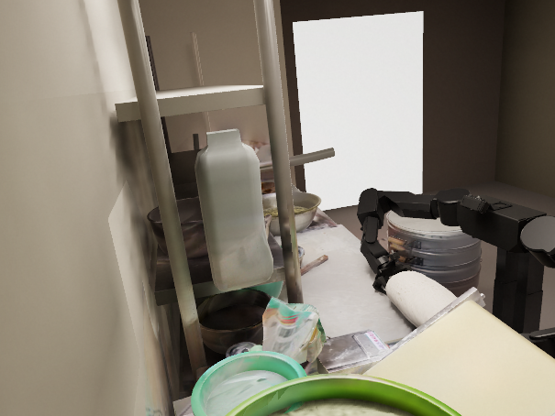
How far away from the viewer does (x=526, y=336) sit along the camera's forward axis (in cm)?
107.5

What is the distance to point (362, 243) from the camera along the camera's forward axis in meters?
1.670

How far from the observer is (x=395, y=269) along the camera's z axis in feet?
5.138

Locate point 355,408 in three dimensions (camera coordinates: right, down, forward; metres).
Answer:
(0.127, 0.328, 0.695)

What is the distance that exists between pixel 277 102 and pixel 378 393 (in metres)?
0.640

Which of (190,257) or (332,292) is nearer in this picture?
(190,257)

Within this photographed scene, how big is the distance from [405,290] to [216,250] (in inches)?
26.93

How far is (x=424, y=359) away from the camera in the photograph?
0.981 m

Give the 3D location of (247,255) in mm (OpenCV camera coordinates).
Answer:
(-71, 111, 999)

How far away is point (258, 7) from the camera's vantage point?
0.927 m

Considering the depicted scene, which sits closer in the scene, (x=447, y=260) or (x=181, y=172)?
(x=447, y=260)

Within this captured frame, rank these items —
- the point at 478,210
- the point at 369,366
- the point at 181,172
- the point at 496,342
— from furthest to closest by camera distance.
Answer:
the point at 181,172, the point at 478,210, the point at 369,366, the point at 496,342

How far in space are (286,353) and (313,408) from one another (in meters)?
0.212

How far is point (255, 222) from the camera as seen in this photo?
989 mm

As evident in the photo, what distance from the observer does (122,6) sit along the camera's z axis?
34.11 inches

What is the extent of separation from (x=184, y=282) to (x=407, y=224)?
1.605m

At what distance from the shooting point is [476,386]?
86.3 cm
